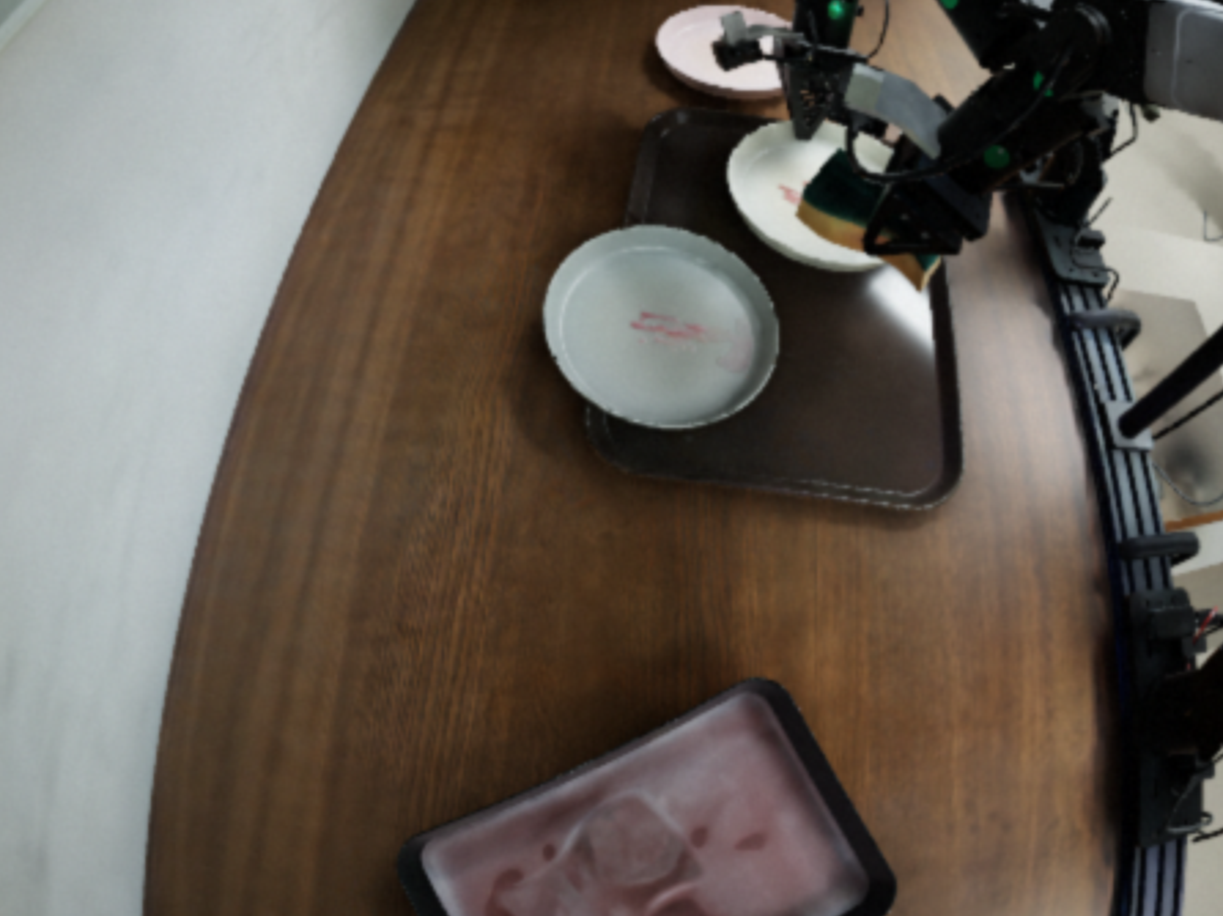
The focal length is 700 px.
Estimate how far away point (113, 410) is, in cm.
38.2
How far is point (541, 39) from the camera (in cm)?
76.8
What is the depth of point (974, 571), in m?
0.467
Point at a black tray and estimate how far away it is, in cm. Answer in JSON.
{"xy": [714, 840], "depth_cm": 37.8}
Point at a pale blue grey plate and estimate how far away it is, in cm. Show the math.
Position in the image: (629, 322)
Edges: (546, 326), (778, 326)
Apparent size = 778 - 546 = 232 px
True size ≈ 18.4 cm
Distance from the camera = focal length * true size / apparent size = 700 * 18.4 / 232 = 55.5 cm
